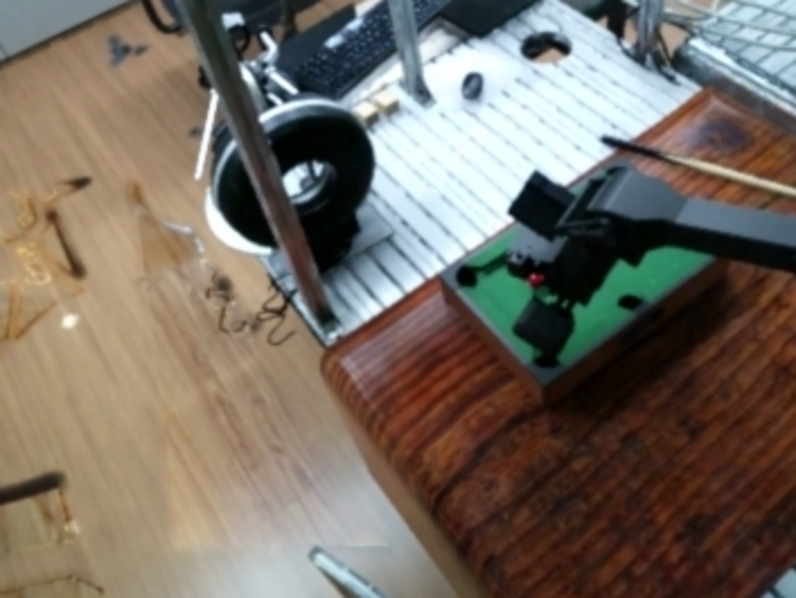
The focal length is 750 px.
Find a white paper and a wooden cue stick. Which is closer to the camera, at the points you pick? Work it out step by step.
White paper: pixel (476, 62), depth ≈ 143.9 cm
Wooden cue stick: pixel (648, 152), depth ≈ 123.4 cm
Compare the depths: 123.4 < 143.9
Closer: wooden cue stick
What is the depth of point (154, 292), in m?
2.138
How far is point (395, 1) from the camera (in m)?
1.227
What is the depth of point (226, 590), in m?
1.620
